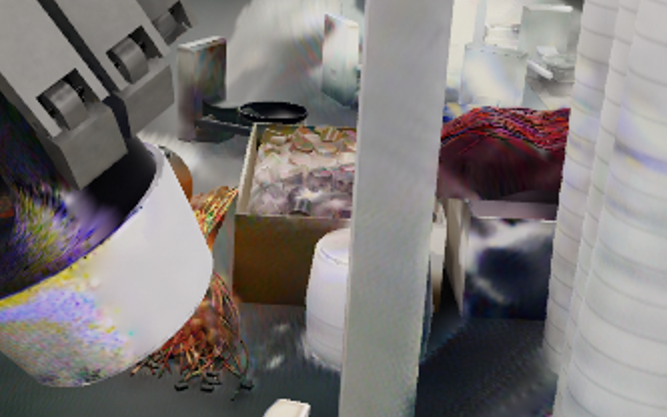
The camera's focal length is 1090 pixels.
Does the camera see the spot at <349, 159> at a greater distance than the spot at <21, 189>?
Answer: yes
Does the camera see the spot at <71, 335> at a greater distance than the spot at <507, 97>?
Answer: no
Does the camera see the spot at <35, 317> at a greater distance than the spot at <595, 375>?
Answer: no
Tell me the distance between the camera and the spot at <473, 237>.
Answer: 1049 mm
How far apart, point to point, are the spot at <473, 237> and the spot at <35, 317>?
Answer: 658 mm
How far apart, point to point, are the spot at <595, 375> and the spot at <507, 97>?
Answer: 1029 mm
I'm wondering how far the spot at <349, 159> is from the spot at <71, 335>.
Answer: 797 mm
